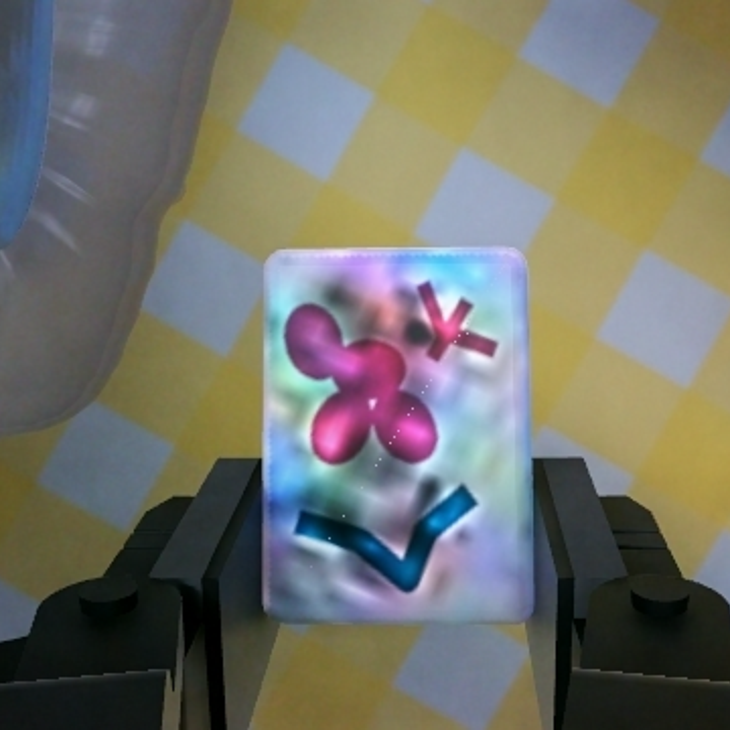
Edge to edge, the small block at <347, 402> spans 1 in.
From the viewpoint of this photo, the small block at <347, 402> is 5 in away.
